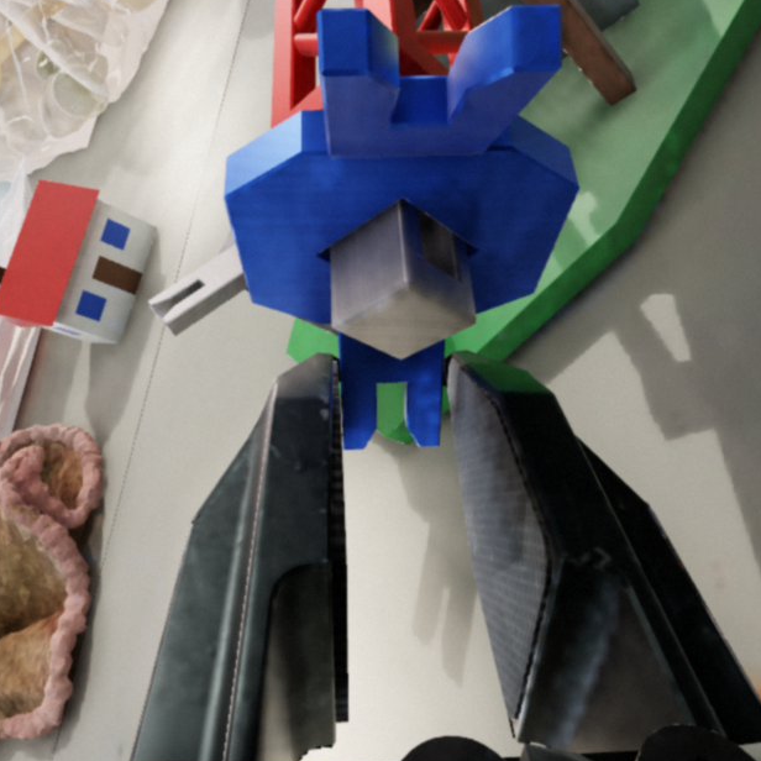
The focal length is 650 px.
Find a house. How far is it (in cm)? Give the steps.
Location: (67, 242)
Edge pixels: (46, 328), (92, 189)
Span in the image = sqrt((92 - 46)^2 + (328 - 189)^2) = 146 px
Physical span: about 7.1 cm
Distance = focal length * physical span / span in the image = 650 * 7.1 / 146 = 31.6 cm
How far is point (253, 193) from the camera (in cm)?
6.6
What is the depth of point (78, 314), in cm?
31.3
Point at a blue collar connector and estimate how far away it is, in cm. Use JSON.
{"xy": [471, 132], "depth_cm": 5.4}
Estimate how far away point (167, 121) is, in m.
0.381
